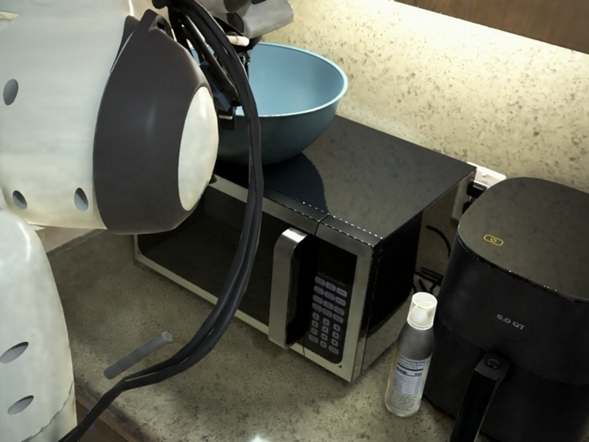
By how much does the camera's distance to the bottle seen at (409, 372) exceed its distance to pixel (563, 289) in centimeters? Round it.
14

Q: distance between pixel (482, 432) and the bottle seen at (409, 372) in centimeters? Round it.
15

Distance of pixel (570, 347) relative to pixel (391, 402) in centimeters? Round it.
28

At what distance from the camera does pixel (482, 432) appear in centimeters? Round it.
105

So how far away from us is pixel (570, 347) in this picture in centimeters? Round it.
91

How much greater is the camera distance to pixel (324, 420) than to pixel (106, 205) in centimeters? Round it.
70

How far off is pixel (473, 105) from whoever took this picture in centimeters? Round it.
117

